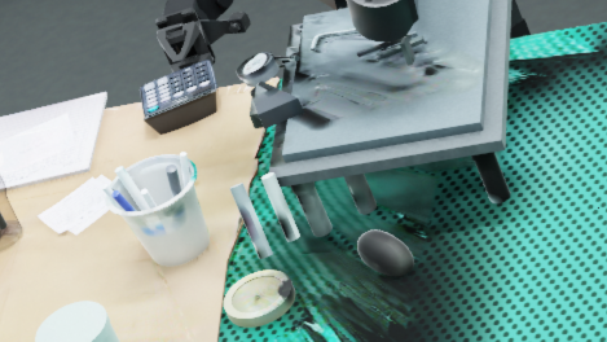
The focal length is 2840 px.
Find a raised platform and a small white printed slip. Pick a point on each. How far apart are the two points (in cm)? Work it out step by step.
Raised platform: at (373, 115), depth ≈ 392.6 cm
Small white printed slip: at (58, 218), depth ≈ 423.8 cm
Gap across the image ≈ 48.5 cm
Depth gap = 423.8 - 392.6 = 31.2 cm
Total distance = √(gap across the image² + depth gap²) = √(48.5² + 31.2²) = 57.7 cm
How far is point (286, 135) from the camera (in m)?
3.963
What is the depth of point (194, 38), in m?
4.457
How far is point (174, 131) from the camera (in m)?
4.317
